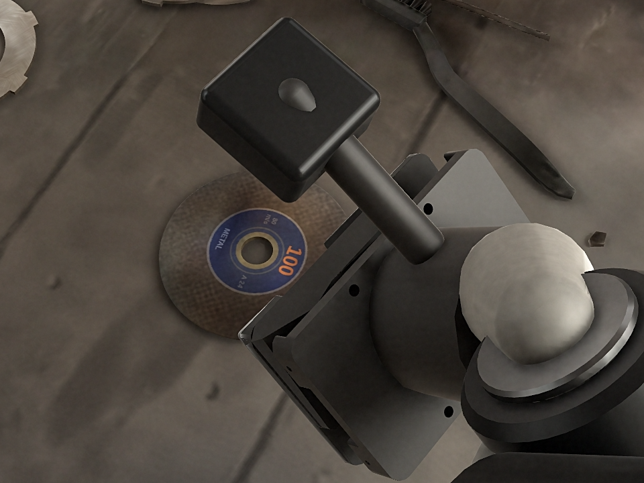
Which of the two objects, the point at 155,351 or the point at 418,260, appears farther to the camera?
the point at 155,351

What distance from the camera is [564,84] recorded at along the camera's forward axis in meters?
0.574

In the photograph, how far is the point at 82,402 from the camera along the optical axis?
48.3cm

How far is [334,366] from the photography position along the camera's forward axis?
1.078ft

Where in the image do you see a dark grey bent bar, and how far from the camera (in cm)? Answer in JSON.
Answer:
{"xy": [543, 167], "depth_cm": 53.7}

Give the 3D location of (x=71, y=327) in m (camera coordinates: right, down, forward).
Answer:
(-0.123, 0.042, 0.503)

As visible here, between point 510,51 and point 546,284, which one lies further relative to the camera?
point 510,51

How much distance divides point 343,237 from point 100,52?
0.290 m

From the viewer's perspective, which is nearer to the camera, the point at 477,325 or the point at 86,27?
the point at 477,325

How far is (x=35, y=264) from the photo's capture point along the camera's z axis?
20.54 inches

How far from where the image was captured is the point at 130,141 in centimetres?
56.0

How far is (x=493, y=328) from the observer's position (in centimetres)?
24.5

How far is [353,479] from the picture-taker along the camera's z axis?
462 millimetres

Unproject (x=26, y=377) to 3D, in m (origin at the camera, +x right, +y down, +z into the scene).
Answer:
(-0.142, 0.065, 0.490)

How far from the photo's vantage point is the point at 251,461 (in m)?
0.467

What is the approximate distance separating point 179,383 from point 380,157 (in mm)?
163

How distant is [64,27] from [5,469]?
0.268m

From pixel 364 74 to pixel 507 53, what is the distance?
3.24 inches
